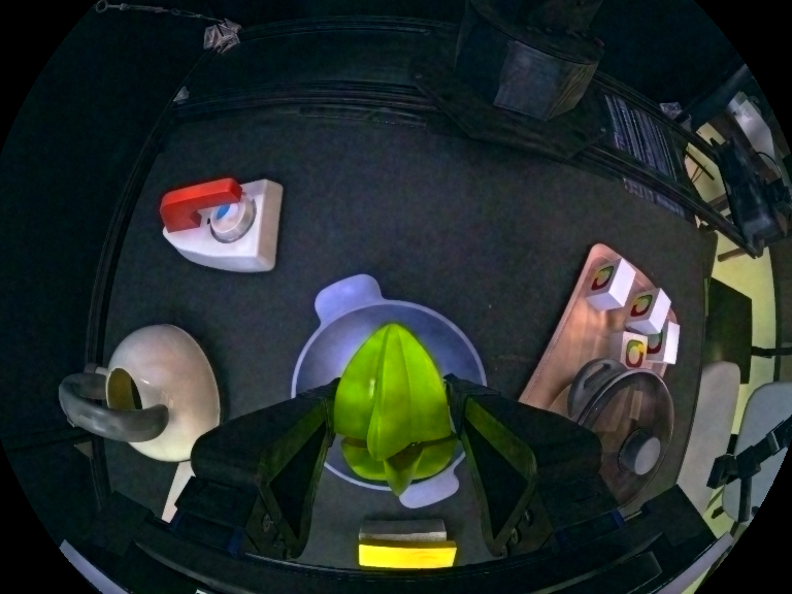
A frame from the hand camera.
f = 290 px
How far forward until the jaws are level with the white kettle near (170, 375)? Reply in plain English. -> Along the gripper's pointing direction, the white kettle near (170, 375) lies ahead of the fingertips by 24mm.
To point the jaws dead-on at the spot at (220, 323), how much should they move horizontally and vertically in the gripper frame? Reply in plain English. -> In the gripper's frame, pointing the fingers straight at the spot at (220, 323) calls for a shift of 154mm left and 15mm down.
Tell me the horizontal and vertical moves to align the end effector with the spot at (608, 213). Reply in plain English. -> For a straight-on approach to the spot at (608, 213), shift the end effector 223mm right and 83mm up.
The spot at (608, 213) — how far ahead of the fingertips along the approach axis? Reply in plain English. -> The forward offset of the spot at (608, 213) from the gripper's fingertips along the approach axis is 145mm.
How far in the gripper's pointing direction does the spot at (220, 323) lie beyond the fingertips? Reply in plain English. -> The along-axis distance from the fingertips to the spot at (220, 323) works out to 92mm.
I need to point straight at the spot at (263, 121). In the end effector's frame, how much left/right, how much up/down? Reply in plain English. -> Aligning the claw with the spot at (263, 121) in the gripper frame takes 145mm left and 177mm up.
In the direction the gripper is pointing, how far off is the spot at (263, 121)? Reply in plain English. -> In the gripper's forward direction, the gap from the tips to the spot at (263, 121) measures 197mm.
